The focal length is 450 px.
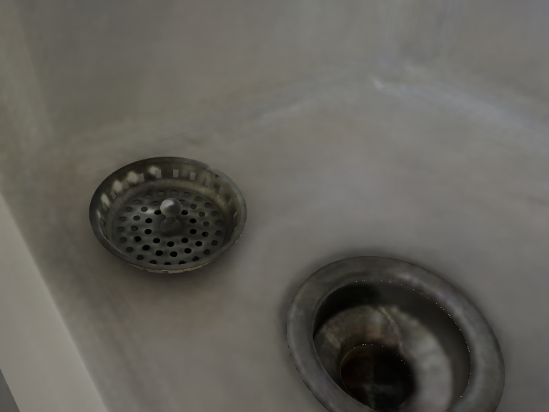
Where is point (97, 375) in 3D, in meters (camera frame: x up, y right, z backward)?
(-0.067, -0.070, -0.178)

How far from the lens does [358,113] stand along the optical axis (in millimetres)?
407

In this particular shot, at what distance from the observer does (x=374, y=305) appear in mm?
285

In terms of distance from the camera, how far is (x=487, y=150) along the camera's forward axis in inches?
14.78

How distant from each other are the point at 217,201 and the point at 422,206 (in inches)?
5.77

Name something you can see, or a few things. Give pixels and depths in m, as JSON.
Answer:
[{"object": "steel sink strainer", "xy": [167, 225], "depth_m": 0.252}]

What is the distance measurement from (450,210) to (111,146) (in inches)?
9.54

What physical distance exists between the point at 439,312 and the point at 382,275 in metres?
0.039

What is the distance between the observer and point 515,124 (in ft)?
1.293

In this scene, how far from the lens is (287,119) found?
1.260ft

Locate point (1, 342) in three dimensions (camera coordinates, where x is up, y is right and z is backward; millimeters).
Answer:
(-5, -10, -17)

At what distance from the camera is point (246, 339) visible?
8.87 inches

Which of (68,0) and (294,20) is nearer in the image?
(68,0)

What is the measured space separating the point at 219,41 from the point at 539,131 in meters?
0.278

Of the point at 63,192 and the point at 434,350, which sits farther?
the point at 63,192

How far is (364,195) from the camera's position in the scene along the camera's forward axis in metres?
0.322

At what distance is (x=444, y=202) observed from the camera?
32.3 centimetres

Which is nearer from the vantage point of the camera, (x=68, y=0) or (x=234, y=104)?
(x=68, y=0)
